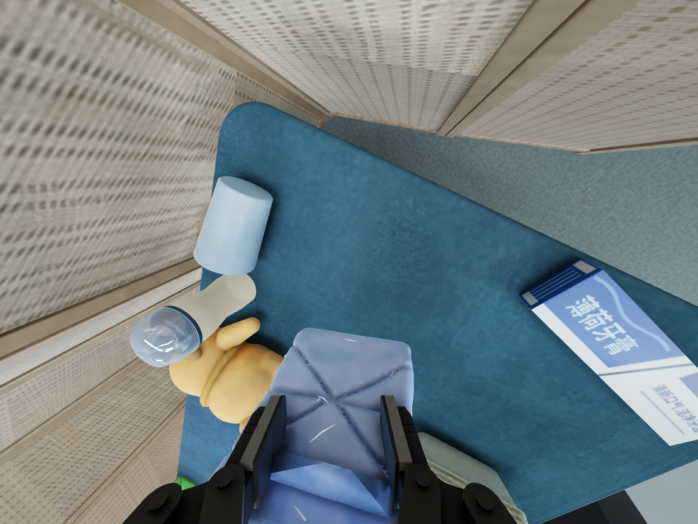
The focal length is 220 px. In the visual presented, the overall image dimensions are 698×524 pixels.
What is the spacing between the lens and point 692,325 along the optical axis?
8.75 inches

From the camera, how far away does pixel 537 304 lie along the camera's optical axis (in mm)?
223

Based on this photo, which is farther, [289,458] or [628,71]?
[628,71]

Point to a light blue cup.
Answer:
(230, 218)

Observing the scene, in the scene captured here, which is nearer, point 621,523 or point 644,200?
point 621,523

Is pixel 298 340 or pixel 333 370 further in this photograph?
pixel 298 340

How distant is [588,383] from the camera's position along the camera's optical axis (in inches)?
10.66

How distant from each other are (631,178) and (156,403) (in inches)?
85.16

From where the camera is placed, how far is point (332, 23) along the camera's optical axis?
264 millimetres

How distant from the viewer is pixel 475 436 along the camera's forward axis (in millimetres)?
346

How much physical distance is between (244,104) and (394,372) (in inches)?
12.01

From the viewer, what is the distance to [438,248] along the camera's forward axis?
0.25 meters

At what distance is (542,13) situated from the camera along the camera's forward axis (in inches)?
7.04

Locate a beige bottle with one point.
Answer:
[194, 321]

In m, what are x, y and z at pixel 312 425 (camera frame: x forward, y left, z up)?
(0.124, 0.020, -0.090)

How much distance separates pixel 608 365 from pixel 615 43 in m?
0.31

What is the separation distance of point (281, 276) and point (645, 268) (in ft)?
4.17

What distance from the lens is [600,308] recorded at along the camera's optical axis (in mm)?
209

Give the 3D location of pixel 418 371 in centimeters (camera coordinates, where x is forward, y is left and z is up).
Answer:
(32.5, -10.1, -15.8)
